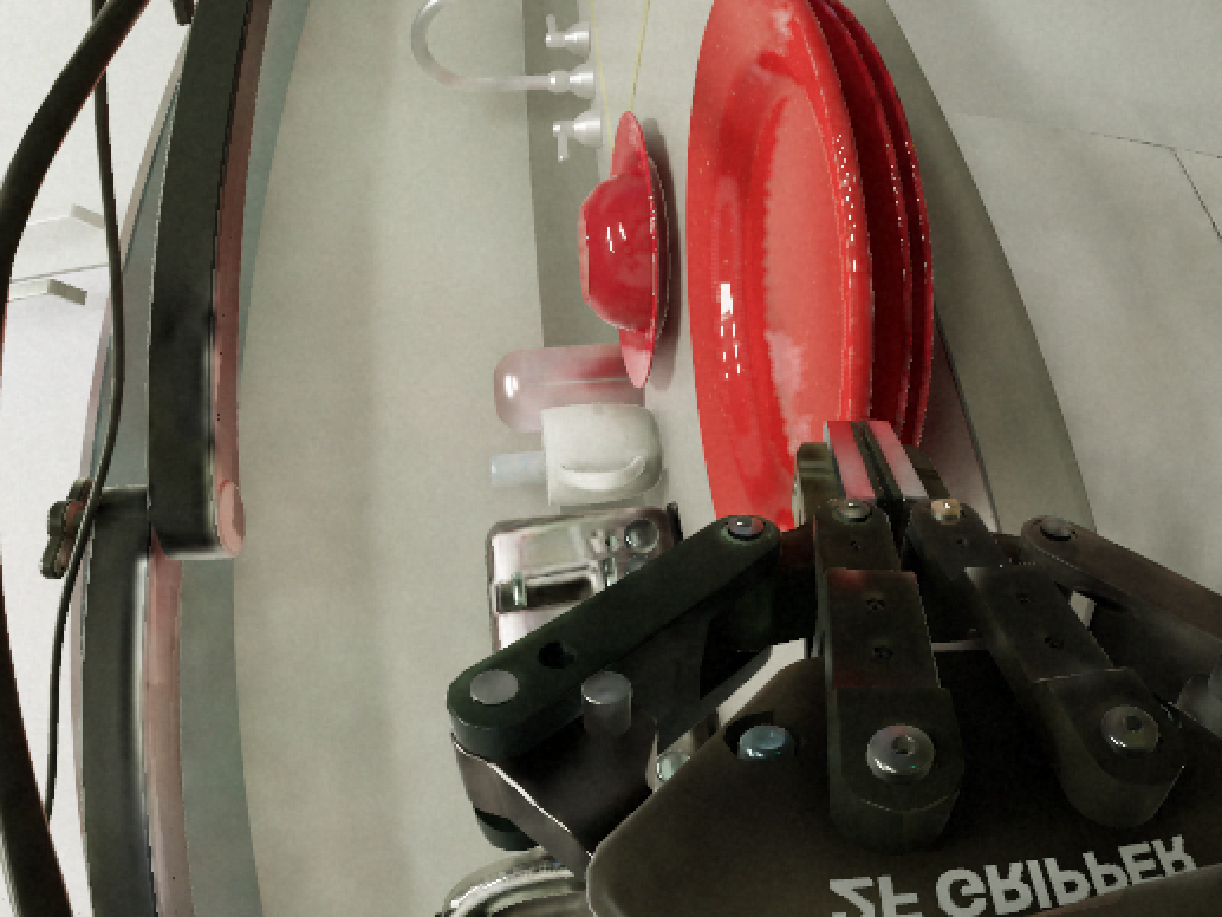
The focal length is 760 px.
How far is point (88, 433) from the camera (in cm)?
48.0
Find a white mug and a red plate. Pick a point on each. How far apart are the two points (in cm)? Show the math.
White mug: at (608, 438), depth ≈ 70.3 cm
Red plate: at (755, 291), depth ≈ 35.6 cm
Gap in the image plane ≈ 13.1 cm
Depth gap = 70.3 − 35.6 = 34.7 cm
Distance = √(gap in the image plane² + depth gap²) = √(13.1² + 34.7²) = 37.1 cm
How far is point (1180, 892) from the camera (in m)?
0.031
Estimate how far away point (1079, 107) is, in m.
0.345
